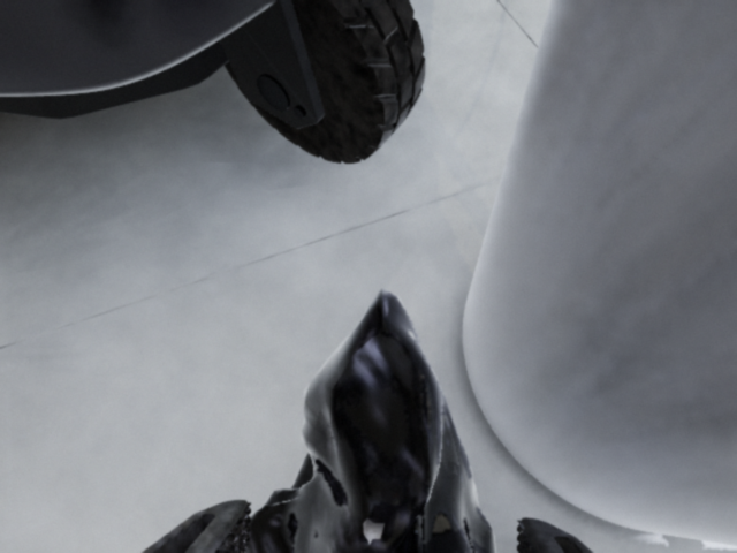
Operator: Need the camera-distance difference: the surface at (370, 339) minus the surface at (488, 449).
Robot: approximately -17.1 centimetres
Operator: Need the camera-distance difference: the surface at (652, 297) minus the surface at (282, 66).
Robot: approximately -16.6 centimetres
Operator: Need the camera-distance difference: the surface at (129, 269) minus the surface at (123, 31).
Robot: approximately 16.6 centimetres
